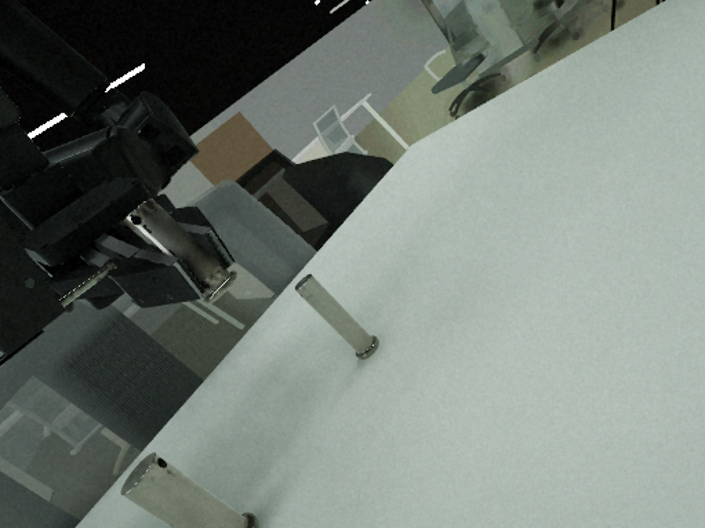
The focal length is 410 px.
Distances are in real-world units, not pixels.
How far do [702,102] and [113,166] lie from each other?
0.439m

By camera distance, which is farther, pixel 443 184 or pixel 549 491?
pixel 443 184

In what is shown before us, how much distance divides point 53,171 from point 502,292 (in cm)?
31.5

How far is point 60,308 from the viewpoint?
161 millimetres

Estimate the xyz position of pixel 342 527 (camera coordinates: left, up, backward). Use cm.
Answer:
(0.4, -10.9, -17.0)

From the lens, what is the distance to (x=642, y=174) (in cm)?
20.7

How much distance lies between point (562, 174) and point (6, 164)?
1.210ft

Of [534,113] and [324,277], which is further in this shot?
[324,277]

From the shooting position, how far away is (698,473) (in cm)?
10.2

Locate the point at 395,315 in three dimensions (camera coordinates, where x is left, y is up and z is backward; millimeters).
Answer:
(-29, -34, -277)

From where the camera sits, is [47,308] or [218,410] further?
[218,410]

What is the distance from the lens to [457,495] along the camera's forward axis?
145mm

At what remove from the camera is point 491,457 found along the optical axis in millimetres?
147

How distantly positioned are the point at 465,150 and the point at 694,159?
276 mm

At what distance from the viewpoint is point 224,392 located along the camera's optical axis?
39.8 centimetres

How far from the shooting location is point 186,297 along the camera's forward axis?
0.760 feet

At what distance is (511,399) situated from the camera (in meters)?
0.160
